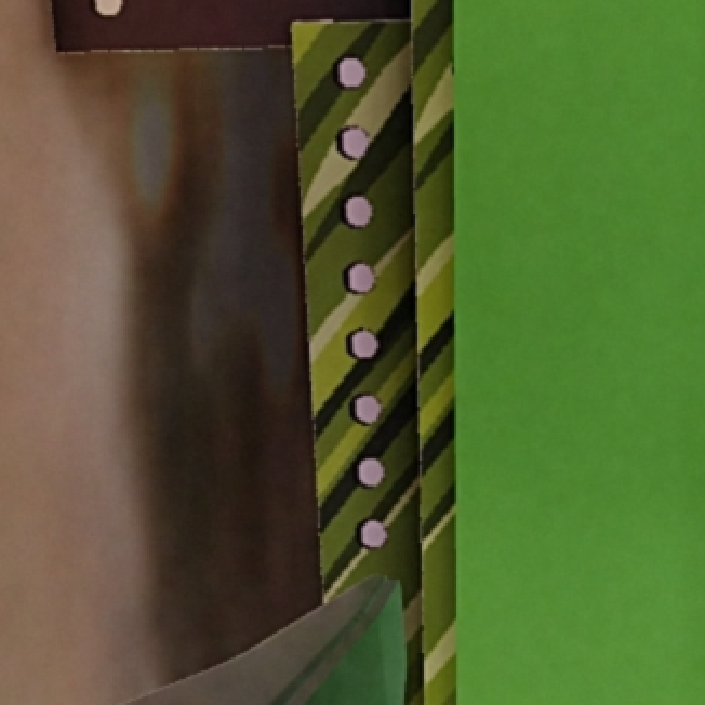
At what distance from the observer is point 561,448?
17.0 cm

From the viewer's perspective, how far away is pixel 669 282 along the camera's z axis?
16.3cm

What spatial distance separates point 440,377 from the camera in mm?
171

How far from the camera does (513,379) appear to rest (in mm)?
168

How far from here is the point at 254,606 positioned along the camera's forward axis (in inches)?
11.20

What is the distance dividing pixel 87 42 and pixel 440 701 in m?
0.083

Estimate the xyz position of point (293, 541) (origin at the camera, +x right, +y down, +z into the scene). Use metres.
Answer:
(-0.012, 0.038, 0.323)

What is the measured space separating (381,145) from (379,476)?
0.125ft

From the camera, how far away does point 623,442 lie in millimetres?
169

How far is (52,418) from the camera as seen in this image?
0.176 m

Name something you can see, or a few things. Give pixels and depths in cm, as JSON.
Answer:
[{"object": "green notebook", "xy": [431, 61], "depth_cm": 16.1}]

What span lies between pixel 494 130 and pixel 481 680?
0.204ft

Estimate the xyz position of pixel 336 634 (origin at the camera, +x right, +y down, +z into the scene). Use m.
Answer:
(-0.001, 0.019, 0.106)

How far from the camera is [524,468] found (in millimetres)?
171
